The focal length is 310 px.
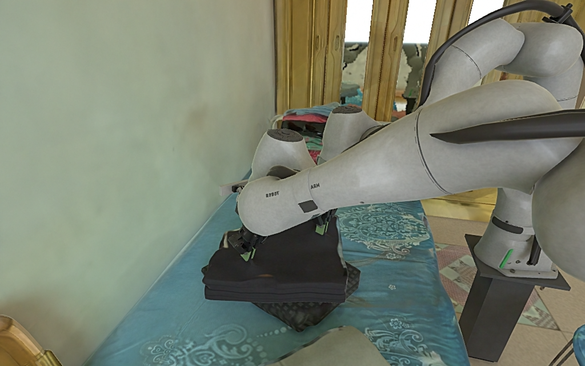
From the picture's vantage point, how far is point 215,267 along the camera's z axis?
2.465ft

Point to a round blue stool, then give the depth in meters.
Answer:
(577, 347), 0.726 meters

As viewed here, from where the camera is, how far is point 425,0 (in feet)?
4.98

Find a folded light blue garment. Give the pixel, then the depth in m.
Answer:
(315,110), 1.573 m

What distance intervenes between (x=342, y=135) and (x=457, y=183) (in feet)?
1.32

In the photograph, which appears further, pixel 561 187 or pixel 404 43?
pixel 404 43

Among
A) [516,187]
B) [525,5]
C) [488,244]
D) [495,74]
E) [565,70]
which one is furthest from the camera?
[495,74]

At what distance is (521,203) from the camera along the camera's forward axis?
0.87 meters

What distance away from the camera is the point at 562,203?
232 mm

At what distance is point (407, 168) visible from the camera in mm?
347

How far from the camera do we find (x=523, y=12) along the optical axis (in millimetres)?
1460

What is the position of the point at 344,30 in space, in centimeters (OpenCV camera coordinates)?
(28.2, -82.2, 165.6)

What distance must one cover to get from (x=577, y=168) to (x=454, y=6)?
1633mm

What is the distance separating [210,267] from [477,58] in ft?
2.50

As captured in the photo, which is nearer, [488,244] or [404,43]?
[488,244]

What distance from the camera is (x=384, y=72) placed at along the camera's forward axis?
1.71m

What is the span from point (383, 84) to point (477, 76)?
1.12 meters

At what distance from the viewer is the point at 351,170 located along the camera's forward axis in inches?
14.48

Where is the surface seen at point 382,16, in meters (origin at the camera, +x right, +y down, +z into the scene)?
(0.467, -0.861, 1.591)
